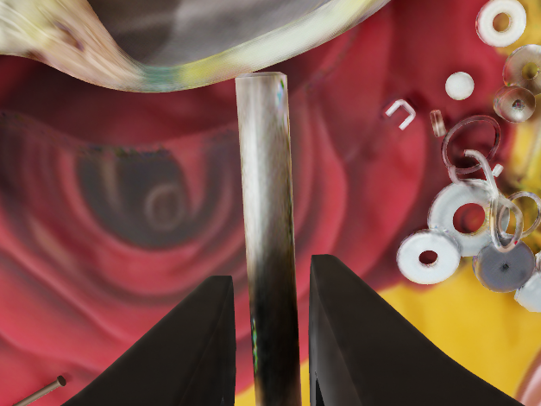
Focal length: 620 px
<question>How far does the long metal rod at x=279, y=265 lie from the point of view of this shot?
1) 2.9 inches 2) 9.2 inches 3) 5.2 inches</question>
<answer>1</answer>
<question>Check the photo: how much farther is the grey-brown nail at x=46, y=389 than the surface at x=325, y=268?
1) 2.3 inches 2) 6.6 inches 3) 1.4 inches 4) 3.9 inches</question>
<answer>2</answer>
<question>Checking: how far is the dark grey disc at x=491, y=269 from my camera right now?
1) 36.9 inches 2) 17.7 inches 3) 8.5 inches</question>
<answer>3</answer>
